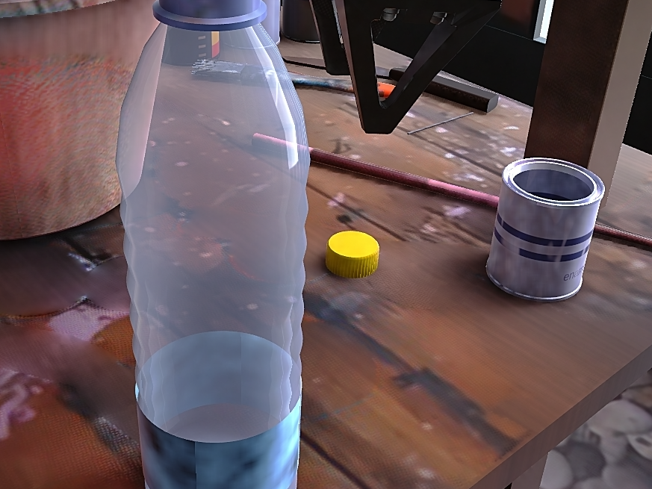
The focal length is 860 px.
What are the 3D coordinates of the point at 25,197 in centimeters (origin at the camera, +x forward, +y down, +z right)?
(49.6, -2.7, -17.3)

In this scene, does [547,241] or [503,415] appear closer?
[503,415]

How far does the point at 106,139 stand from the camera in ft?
1.66

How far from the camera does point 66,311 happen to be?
463mm

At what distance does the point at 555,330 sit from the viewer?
1.540 ft

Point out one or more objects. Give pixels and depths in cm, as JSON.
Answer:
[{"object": "knife", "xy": [441, 86], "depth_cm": 72.7}, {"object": "blue striped white can", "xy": [549, 228], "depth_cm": 46.6}, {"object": "yellow bottle cap", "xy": [363, 253], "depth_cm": 49.9}, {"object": "water bottle", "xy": [197, 136], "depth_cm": 24.5}, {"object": "long thin rod", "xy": [469, 193], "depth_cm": 58.0}]

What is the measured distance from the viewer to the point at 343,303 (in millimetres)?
481

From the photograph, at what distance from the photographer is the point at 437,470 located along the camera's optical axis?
380mm

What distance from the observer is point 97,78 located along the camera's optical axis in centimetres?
47.2

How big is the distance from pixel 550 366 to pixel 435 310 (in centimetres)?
7.0

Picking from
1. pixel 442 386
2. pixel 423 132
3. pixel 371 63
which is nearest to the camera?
pixel 371 63

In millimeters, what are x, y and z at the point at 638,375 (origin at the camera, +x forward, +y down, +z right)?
(470, 71, 169)

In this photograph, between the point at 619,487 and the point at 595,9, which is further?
the point at 619,487

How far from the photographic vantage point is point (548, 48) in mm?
535

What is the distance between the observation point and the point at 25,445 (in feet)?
1.25

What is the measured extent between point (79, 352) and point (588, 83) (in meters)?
0.33

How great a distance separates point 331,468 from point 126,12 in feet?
0.86

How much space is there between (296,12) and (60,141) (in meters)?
0.40
